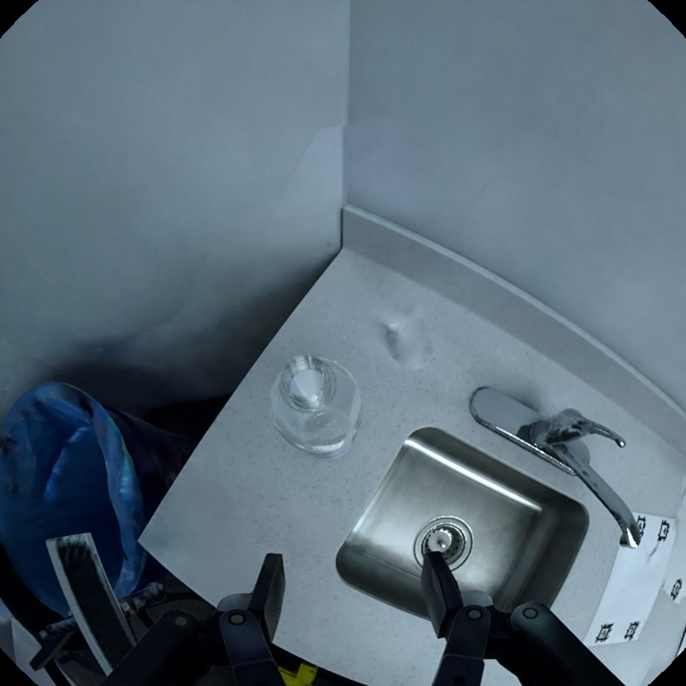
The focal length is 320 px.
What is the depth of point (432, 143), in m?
0.305
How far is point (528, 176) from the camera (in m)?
0.270
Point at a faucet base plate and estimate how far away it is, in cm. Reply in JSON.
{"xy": [506, 417], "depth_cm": 42.3}
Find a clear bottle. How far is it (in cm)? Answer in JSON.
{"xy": [305, 406], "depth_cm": 17.4}
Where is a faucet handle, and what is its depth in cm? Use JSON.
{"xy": [557, 432], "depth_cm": 34.7}
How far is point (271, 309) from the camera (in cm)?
71.1
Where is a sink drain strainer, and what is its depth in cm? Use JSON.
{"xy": [438, 538], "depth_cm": 52.4}
